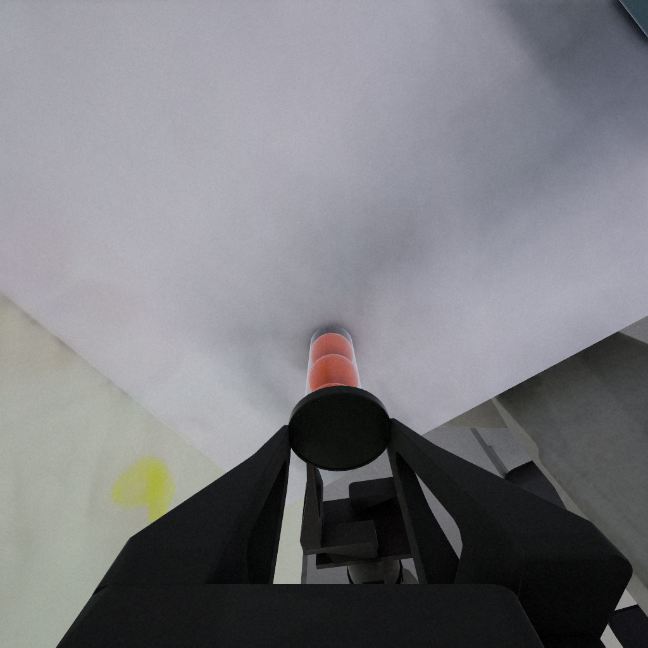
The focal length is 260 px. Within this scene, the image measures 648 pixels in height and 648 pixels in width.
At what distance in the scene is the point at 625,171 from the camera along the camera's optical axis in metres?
0.219

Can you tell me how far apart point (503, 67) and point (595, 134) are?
0.094 meters

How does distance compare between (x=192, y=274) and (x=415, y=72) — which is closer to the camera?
(x=415, y=72)

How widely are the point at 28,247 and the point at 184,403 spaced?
0.701 ft

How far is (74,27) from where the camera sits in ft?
0.609

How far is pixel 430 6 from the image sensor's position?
0.180 metres

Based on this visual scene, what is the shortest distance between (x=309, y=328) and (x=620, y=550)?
304 mm

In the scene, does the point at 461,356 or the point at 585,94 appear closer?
the point at 585,94

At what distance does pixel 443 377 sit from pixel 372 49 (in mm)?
302

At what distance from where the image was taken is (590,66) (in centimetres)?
19.3

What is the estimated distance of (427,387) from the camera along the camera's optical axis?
309mm

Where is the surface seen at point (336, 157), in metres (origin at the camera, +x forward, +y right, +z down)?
(0.216, 0.011, -0.138)

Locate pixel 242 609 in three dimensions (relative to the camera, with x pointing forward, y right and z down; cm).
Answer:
(4.0, -1.3, 4.4)

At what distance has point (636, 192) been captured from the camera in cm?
22.6

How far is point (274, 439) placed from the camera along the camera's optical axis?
0.334 feet

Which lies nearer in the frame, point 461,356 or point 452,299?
point 452,299

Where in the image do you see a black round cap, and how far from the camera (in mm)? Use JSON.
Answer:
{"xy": [361, 423], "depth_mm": 115}

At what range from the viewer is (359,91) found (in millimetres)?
199
